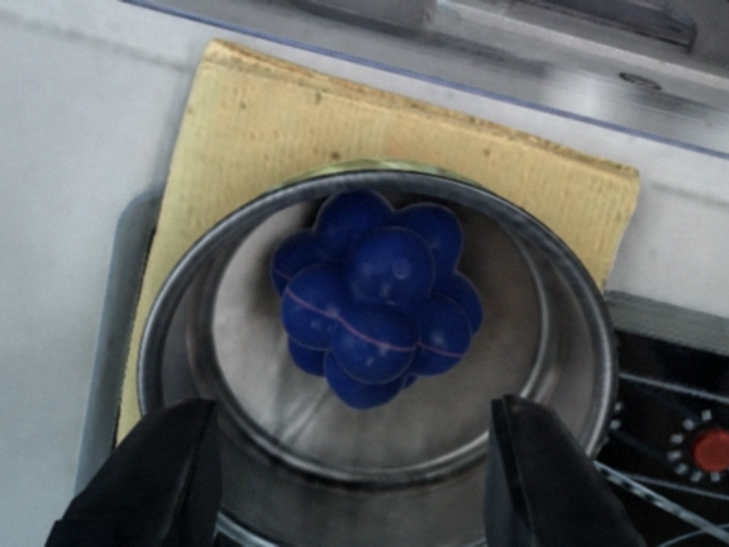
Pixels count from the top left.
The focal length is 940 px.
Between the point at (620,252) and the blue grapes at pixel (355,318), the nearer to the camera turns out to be the blue grapes at pixel (355,318).
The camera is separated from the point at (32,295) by 22.7 centimetres.
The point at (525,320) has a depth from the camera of 21.8 centimetres.
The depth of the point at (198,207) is 20.7 centimetres.
